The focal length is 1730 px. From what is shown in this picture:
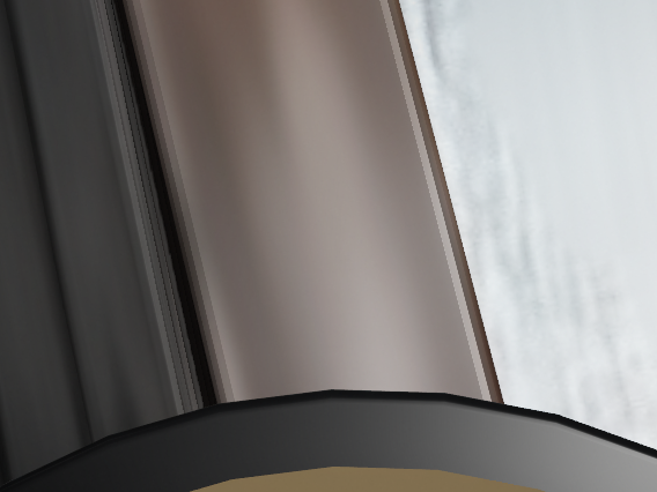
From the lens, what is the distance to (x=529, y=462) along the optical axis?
0.10m

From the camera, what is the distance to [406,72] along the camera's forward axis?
207mm

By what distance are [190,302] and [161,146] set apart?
0.03 metres

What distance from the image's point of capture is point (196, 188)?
0.21 metres

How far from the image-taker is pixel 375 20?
20.8cm

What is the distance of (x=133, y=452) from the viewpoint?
99mm

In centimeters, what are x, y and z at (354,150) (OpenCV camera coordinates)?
(0.3, -1.1, 20.6)

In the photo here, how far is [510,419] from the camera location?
9.9 centimetres

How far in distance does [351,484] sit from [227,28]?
0.12 m

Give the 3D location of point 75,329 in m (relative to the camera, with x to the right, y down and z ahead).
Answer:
(-0.026, 0.008, 0.176)

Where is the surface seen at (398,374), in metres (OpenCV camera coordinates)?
(0.008, 0.015, 0.201)

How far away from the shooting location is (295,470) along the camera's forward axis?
9.9 centimetres

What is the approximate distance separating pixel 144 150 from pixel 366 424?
0.384ft

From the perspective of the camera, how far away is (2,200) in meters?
0.18

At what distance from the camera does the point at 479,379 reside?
201 mm
